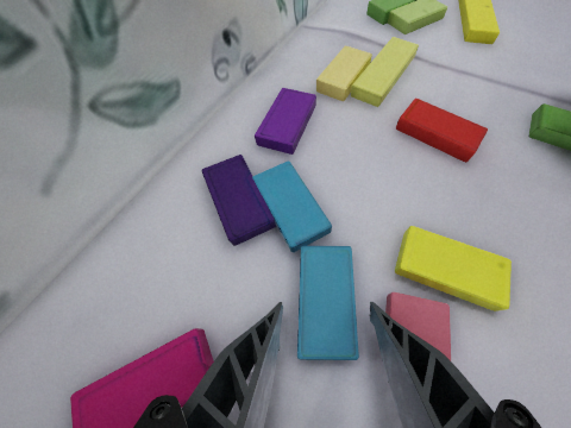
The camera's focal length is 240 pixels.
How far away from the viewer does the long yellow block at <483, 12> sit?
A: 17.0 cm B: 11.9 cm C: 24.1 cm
C
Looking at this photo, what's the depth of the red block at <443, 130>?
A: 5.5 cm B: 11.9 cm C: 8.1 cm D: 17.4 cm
D
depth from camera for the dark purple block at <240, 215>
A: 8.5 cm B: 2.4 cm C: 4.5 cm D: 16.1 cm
D
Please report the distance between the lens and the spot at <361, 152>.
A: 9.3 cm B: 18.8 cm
B
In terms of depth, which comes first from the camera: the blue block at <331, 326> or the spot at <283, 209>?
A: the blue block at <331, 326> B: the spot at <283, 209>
A
